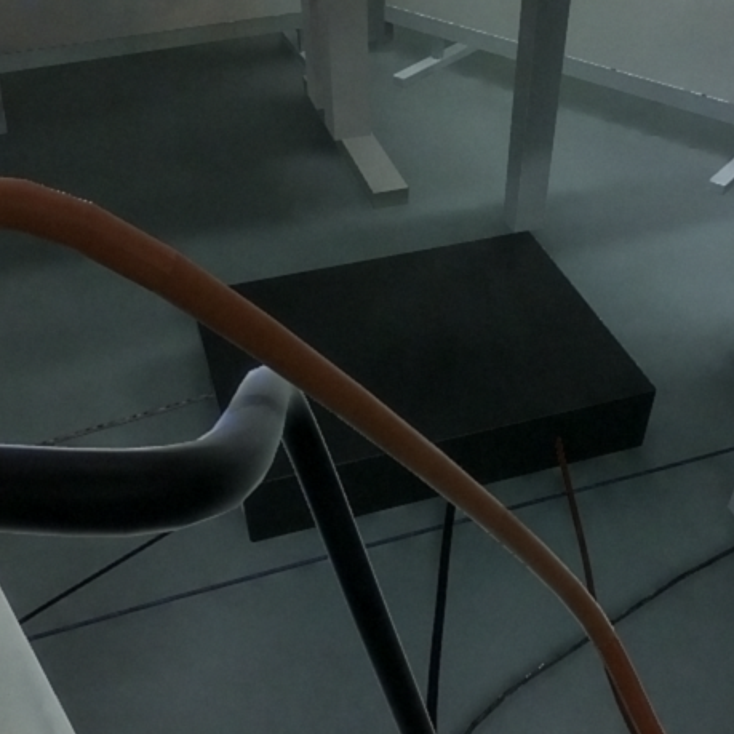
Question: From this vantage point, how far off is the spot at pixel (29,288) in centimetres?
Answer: 134.7 cm.

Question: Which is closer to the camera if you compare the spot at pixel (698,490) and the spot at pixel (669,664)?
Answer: The spot at pixel (669,664).

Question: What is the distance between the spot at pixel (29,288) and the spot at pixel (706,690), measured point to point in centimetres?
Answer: 106.3 cm.

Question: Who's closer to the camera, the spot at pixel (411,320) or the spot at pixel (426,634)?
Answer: The spot at pixel (426,634).

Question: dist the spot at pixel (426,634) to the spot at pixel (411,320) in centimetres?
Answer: 40.4 cm.

